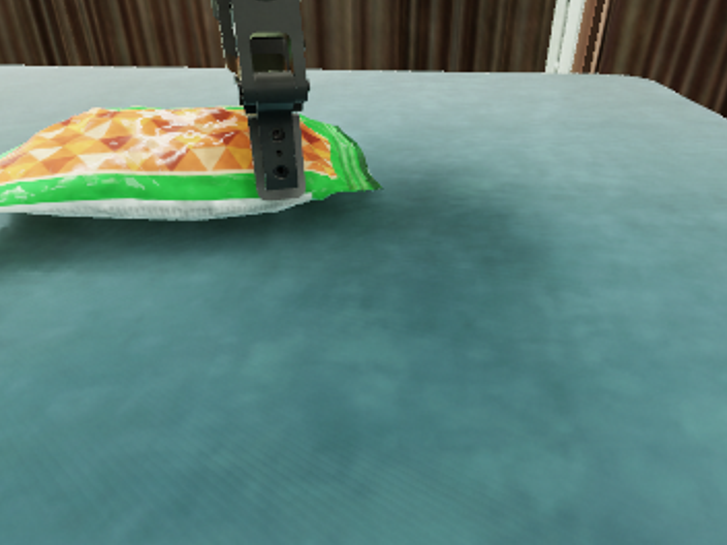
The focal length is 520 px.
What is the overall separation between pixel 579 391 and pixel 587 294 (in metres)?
0.060

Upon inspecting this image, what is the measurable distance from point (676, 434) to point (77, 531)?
16.3 cm

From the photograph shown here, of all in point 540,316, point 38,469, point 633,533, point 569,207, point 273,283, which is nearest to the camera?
point 633,533

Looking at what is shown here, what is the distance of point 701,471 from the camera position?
140 millimetres

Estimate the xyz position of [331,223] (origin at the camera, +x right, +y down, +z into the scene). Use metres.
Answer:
(-0.016, -0.026, 0.272)

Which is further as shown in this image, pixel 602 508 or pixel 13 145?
pixel 13 145

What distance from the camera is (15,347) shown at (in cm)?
19.1

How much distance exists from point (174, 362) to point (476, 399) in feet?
0.336

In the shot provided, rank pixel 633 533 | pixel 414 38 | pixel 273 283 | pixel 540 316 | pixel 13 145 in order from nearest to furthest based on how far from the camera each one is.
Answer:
pixel 633 533 < pixel 540 316 < pixel 273 283 < pixel 13 145 < pixel 414 38

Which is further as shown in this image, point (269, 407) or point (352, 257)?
point (352, 257)

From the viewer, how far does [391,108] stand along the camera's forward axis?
0.476 meters

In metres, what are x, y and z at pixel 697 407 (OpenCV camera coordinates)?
(0.105, 0.042, 0.159)

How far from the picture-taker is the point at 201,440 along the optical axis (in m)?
0.154

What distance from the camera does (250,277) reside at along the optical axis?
22.8cm

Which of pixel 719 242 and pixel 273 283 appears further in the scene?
pixel 719 242

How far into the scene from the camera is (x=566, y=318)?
0.199 metres

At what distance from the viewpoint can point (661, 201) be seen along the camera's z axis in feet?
0.959

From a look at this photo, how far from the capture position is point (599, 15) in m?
0.755

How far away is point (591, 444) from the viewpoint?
0.486ft

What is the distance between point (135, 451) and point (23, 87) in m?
0.547

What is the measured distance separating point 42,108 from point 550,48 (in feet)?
2.147

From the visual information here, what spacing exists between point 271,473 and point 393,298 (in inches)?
3.54

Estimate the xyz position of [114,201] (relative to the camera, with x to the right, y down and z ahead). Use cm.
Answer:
(-10.9, -3.2, 23.3)
